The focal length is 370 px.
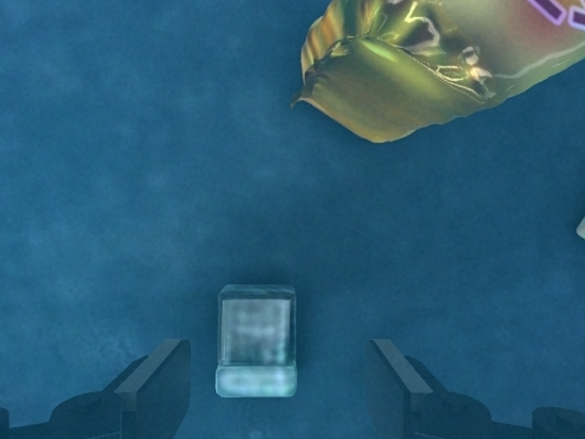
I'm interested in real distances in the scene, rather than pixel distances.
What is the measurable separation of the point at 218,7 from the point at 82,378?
150mm

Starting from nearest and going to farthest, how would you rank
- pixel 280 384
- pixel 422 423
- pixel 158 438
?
1. pixel 422 423
2. pixel 158 438
3. pixel 280 384

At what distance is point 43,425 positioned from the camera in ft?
0.245

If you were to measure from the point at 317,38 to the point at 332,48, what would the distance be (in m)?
0.021

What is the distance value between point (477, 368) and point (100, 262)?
0.496ft

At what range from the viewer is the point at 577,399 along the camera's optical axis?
0.150 metres

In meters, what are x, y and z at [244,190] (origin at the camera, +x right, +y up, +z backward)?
(-0.018, 0.011, -0.143)

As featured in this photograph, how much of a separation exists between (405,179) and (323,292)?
5.4cm

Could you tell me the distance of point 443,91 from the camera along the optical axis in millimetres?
96

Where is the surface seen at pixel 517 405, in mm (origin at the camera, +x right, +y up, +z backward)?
(88, -73, -149)

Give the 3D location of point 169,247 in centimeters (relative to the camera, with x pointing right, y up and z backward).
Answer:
(-4.7, -1.1, -14.2)

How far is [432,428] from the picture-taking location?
6.6 centimetres

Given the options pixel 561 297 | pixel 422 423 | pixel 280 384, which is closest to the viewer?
pixel 422 423

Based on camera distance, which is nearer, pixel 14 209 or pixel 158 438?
pixel 158 438

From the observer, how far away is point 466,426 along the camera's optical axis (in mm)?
67

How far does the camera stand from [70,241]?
0.140m

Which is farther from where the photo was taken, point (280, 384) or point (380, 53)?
point (280, 384)

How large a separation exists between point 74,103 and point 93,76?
0.50 inches

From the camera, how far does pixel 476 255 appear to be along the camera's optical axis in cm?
14.7

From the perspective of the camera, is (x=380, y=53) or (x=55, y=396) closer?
(x=380, y=53)

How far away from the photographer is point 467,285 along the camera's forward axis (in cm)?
14.7

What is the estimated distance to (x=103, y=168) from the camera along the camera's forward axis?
140mm

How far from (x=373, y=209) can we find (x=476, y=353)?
2.73 inches
